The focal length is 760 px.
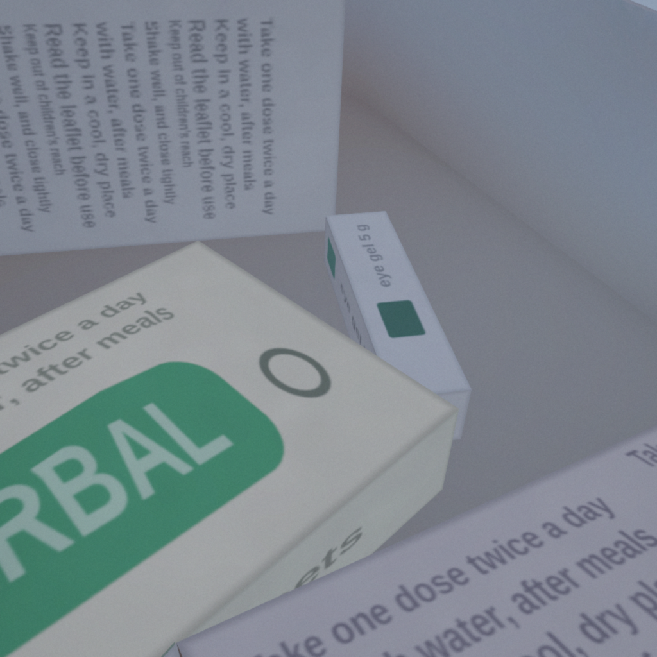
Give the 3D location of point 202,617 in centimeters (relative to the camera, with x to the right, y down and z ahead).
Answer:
(-2.1, 4.9, 12.8)

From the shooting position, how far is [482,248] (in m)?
0.267

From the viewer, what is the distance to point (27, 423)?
0.525 feet

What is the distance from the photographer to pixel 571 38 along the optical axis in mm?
243

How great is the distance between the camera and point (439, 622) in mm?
110

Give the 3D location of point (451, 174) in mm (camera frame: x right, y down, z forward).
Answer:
(50, -62, 308)

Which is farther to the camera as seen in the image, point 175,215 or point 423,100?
point 423,100

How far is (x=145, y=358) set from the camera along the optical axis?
17.6cm

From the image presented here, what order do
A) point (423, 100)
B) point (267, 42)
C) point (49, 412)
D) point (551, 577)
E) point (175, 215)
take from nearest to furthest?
point (551, 577) < point (49, 412) < point (267, 42) < point (175, 215) < point (423, 100)

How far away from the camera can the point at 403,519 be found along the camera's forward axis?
0.175m

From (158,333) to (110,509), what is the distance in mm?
51

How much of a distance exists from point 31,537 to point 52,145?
0.448 ft

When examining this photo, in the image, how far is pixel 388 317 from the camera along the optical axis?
207 mm

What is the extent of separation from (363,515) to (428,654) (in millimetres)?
52

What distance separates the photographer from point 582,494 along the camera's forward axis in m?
0.132

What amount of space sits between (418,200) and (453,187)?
18 mm

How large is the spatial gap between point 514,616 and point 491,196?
0.690 ft

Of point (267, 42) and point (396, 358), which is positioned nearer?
point (396, 358)

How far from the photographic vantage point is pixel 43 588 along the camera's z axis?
13.1 centimetres

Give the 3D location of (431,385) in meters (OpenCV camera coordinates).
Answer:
(0.025, 0.014, 0.187)

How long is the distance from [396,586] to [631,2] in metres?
0.187

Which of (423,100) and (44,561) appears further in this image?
(423,100)

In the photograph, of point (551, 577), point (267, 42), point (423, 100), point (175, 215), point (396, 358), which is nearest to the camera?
point (551, 577)
